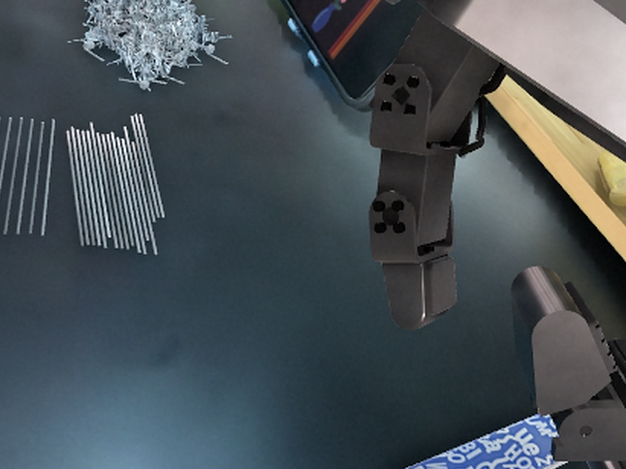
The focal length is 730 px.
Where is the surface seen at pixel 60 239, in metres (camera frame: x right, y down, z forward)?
(-0.102, 0.002, 0.307)

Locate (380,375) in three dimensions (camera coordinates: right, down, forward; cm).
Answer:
(2.9, 6.0, 30.8)

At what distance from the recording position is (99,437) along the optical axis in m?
0.253

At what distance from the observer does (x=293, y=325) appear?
0.313 metres

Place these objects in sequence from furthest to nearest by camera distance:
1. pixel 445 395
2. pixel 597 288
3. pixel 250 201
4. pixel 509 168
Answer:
pixel 509 168 > pixel 597 288 > pixel 250 201 > pixel 445 395

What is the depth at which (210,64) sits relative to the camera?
43.1cm

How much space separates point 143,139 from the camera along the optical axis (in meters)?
0.366

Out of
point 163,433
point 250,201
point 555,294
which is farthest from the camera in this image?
point 250,201

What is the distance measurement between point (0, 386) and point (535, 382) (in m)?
0.182

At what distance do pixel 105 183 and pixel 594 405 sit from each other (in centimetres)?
24.1

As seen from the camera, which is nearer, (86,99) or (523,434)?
(523,434)

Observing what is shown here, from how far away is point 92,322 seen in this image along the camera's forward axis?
0.284 metres

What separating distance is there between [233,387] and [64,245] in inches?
3.60

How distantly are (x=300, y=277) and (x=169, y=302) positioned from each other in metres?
0.062

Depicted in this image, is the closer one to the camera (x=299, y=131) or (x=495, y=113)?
(x=299, y=131)

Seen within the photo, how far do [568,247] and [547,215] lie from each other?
0.087 feet

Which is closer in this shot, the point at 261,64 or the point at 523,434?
the point at 523,434

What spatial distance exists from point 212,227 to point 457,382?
0.431ft

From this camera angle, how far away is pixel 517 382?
0.330 meters

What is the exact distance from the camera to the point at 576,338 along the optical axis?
0.512 feet

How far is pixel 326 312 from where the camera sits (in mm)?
324

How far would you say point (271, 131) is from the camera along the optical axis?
0.405 metres

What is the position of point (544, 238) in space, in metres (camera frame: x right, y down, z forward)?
(0.136, 0.002, 0.418)
